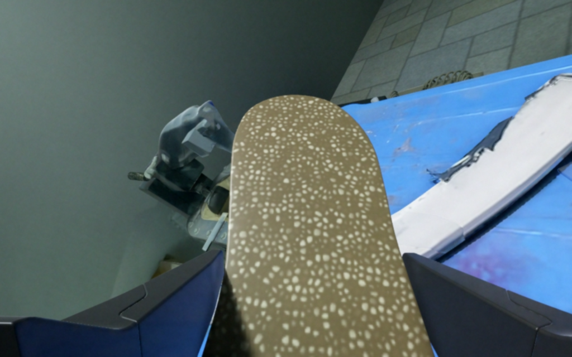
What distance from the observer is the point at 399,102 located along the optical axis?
0.313 meters

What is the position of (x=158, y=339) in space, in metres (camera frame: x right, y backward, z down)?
(-0.028, -0.061, 0.035)

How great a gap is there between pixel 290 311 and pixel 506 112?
234 millimetres

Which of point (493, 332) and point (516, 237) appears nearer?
point (493, 332)

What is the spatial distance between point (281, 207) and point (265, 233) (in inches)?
0.48

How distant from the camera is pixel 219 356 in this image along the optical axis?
0.267ft

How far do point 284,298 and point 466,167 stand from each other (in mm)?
178

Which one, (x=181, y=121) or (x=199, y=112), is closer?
(x=199, y=112)

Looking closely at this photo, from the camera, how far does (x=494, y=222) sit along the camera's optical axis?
179 millimetres

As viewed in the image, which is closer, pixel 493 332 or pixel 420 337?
pixel 493 332

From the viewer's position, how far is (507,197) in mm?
173

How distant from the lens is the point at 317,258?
0.321 ft

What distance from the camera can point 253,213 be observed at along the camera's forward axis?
107mm

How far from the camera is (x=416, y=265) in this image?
9.3 cm

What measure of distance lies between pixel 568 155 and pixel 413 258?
0.158 metres

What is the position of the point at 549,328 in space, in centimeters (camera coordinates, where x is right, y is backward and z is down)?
(5.0, -5.4, 2.9)

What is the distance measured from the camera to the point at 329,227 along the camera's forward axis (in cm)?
10.4
